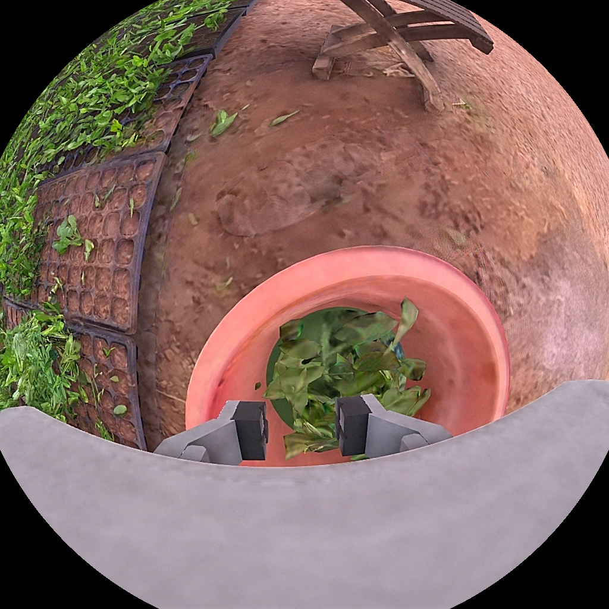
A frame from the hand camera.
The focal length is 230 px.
From the viewpoint of this photo, the green leaf scraps @ (302, 343) are 18.3 cm away.
The image puts the spot at (279, 290) at a depth of 10.5 cm.
In this photo, of the spot at (253, 320) and the wooden stool @ (430, 80), the one closer to the camera is the spot at (253, 320).
The green cutting @ (66, 235) sits 23.8 cm from the camera.
The direct distance between the green cutting @ (66, 235) and the green leaf scraps @ (302, 343) works out to 44.0 cm.
The distance from the spot at (145, 231) to the wooden stool @ (430, 80) is 56.0 cm.
